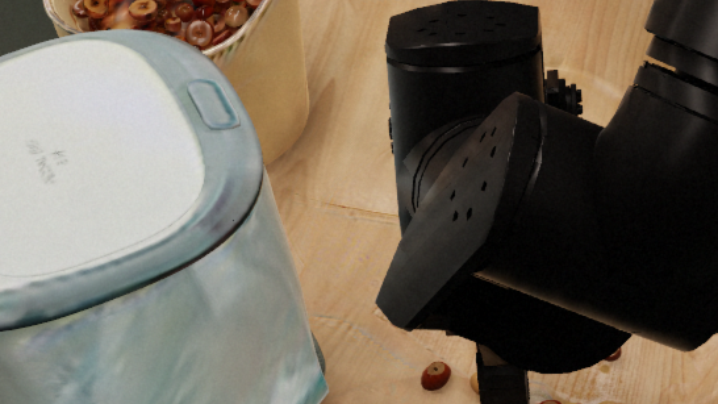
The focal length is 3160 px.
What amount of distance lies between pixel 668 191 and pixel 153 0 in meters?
0.768

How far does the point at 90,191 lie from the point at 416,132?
0.752ft

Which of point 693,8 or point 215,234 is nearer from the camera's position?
point 693,8

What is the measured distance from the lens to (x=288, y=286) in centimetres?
171.6

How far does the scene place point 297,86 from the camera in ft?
6.649

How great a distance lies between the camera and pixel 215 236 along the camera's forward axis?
167.2cm

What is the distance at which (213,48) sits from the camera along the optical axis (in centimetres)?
192.8

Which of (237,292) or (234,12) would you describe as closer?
(237,292)

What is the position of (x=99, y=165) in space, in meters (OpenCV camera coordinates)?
(-0.140, -0.020, 1.700)

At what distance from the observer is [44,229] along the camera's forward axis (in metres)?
1.674

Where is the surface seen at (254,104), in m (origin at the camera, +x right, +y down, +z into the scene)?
(-0.066, -0.061, 1.987)

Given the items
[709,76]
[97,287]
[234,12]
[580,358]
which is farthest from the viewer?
[234,12]

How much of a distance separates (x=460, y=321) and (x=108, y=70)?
0.425 metres

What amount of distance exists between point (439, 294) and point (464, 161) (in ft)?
0.189

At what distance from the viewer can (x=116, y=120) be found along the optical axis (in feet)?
5.647

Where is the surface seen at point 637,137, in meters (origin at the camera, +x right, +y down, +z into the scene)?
(0.111, -0.026, 1.259)

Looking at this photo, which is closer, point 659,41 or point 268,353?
point 659,41

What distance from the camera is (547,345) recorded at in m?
1.395

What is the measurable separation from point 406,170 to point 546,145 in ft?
0.876

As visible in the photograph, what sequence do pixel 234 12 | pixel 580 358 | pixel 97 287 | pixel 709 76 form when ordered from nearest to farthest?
pixel 709 76 → pixel 580 358 → pixel 97 287 → pixel 234 12

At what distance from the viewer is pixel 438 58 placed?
1520 mm

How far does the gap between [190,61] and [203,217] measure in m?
0.119

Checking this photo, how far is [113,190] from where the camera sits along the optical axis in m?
1.688
